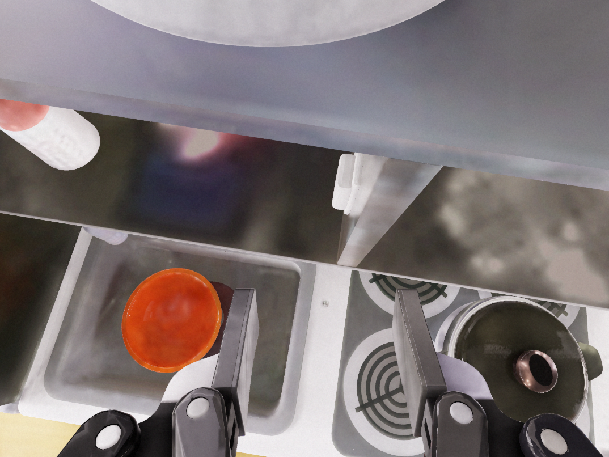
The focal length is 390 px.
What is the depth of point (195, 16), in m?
0.062
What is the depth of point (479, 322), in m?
0.345
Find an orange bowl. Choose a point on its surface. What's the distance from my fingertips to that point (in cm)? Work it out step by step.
Where the fingertips would meet: pixel (326, 304), depth ≈ 13.7 cm
Orange bowl: pixel (172, 305), depth ≈ 47.3 cm
Ahead = object depth - fingertip depth = 47.3 - 13.7 = 33.6 cm
Right of the fingertips ≈ -18.1 cm
Down from the fingertips ≈ 9.5 cm
Straight-line distance = sqrt(ahead^2 + right^2 + down^2) = sqrt(33.6^2 + (-18.1)^2 + 9.5^2) = 39.3 cm
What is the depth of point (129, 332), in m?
0.426
